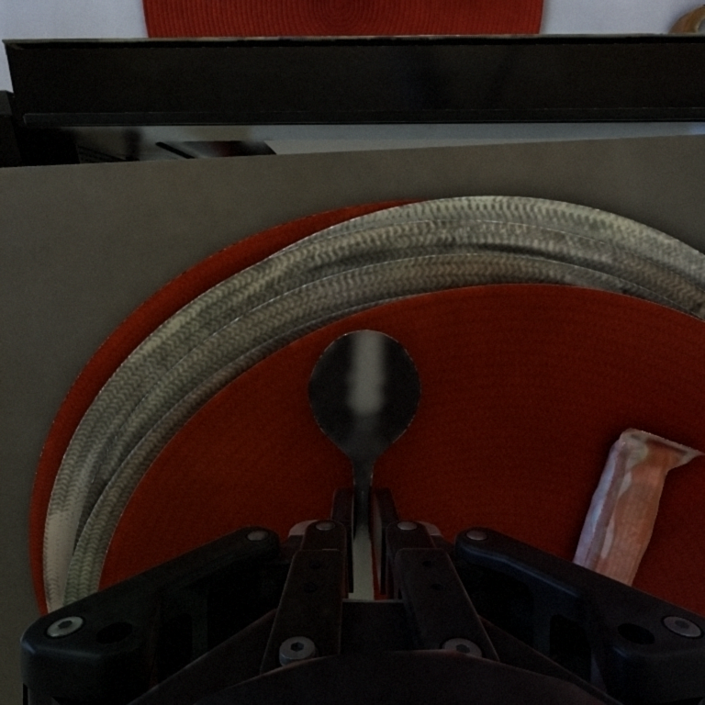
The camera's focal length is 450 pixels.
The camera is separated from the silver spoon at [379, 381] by 15.0 cm.
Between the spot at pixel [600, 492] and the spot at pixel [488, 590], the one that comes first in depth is the spot at pixel [488, 590].
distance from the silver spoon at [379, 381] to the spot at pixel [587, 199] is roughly 11.4 cm
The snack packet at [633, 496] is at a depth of 18.7 cm.
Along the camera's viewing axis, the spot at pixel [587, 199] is 18.0 cm out.
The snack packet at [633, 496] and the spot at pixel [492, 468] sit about 5.7 cm from each other.
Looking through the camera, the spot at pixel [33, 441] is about 21.0 cm away.
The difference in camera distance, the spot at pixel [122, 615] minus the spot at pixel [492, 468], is -11.0 cm.
